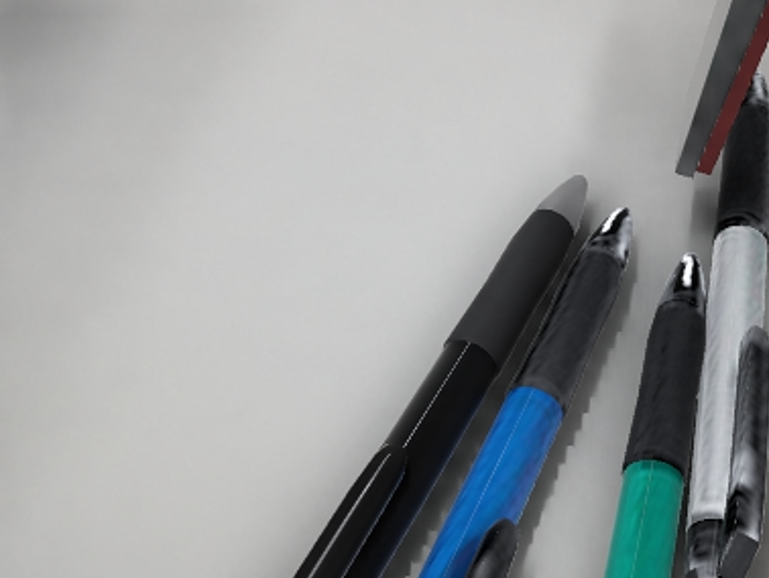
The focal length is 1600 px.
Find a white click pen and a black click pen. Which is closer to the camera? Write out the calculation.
White click pen: at (739, 208), depth ≈ 30.8 cm
Black click pen: at (365, 538), depth ≈ 23.4 cm
Compare the depths: 23.4 < 30.8
Answer: black click pen
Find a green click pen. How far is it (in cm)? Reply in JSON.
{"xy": [666, 387], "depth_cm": 27.2}
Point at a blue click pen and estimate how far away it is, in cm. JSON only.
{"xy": [580, 306], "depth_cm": 28.0}
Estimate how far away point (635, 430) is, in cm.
26.8
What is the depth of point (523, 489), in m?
0.253
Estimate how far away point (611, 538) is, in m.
0.254
